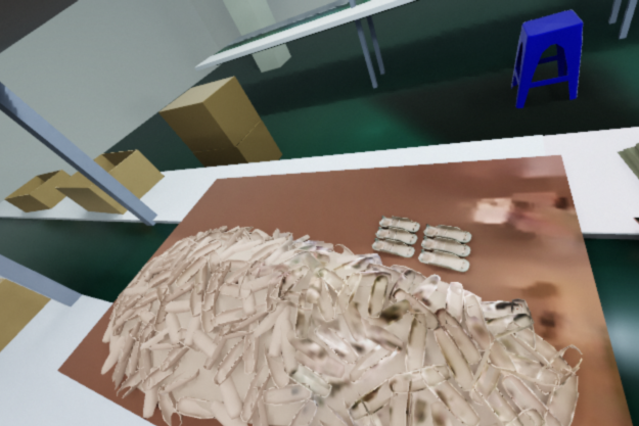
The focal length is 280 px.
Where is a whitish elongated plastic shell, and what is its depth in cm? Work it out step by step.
Pixel: (445, 242)
Edge pixels: (422, 241), (470, 250)
Size in pixels = sqrt((470 - 422)^2 + (250 - 241)^2) = 49 px
Actual size ≈ 9.3 cm
Distance = focal length * actual size / size in pixels = 280 * 9.3 / 49 = 53.1 cm
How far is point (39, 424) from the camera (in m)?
0.605
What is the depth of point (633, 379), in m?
0.366
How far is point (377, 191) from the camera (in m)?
0.746
